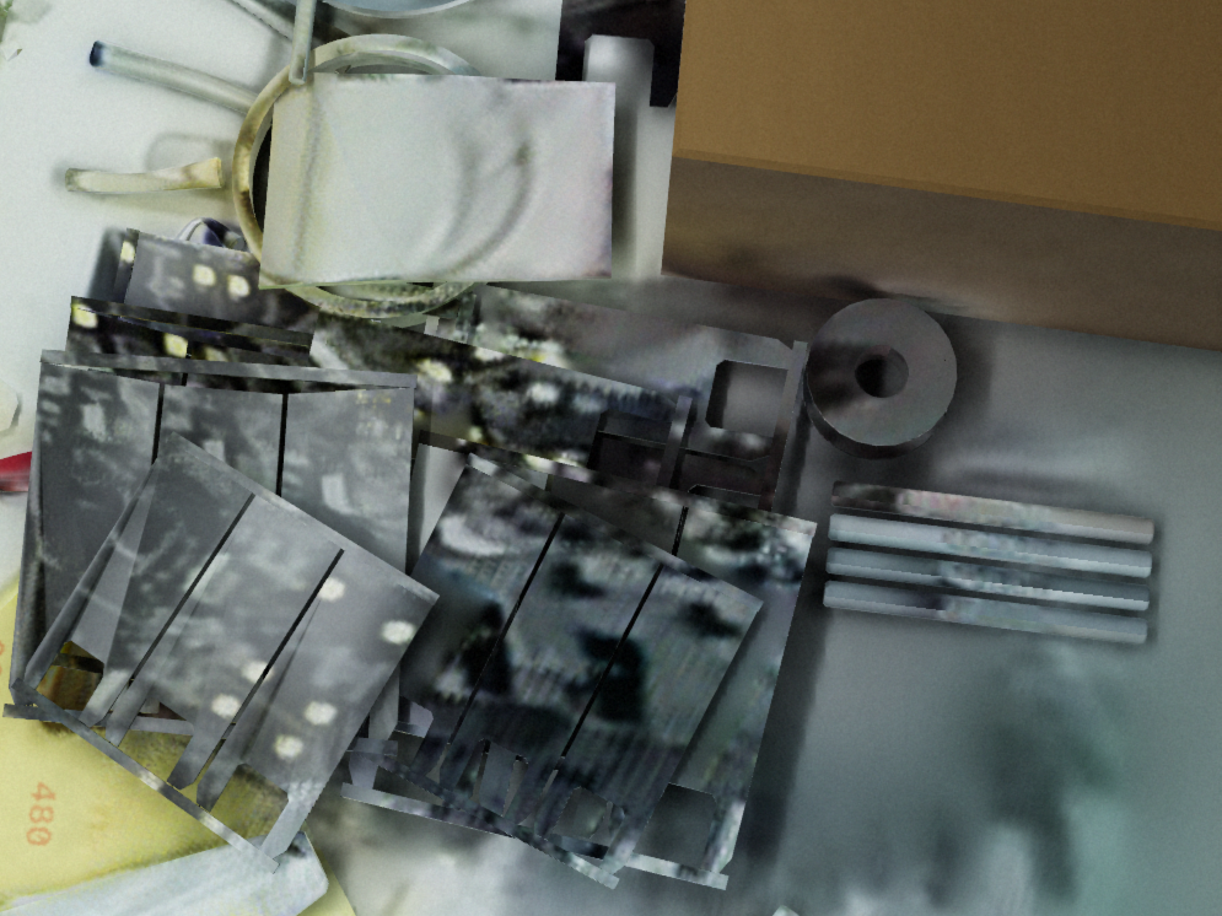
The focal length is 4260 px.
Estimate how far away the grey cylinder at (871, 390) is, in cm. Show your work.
True size: about 4.9 cm
Edge pixels: (842, 451), (914, 306)
Size in pixels = sqrt((914 - 842)^2 + (451 - 306)^2) = 162 px
Depth = focal length * true size / size in pixels = 4260 * 4.9 / 162 = 128.9 cm
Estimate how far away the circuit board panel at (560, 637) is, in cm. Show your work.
True size: about 9.3 cm
Edge pixels: (471, 814), (617, 526)
Size in pixels = sqrt((617 - 471)^2 + (814 - 526)^2) = 323 px
Depth = focal length * true size / size in pixels = 4260 * 9.3 / 323 = 122.7 cm
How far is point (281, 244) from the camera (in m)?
1.27
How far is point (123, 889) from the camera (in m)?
1.24
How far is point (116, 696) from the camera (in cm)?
123.3
